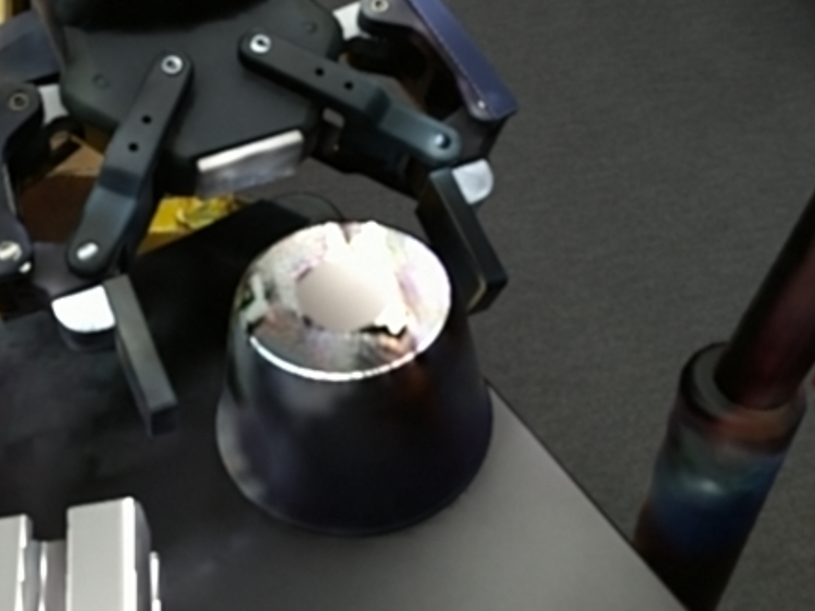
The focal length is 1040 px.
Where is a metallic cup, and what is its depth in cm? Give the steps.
Pixel: (319, 424)
Edges: (355, 220), (355, 536)
Apparent size = 536 - 220 = 316 px
Physical size: about 8.4 cm
Depth = focal length * physical size / apparent size = 1040 * 8.4 / 316 = 27.6 cm
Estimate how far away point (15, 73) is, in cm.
36.5
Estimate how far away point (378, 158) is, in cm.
29.8
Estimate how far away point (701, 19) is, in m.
2.01
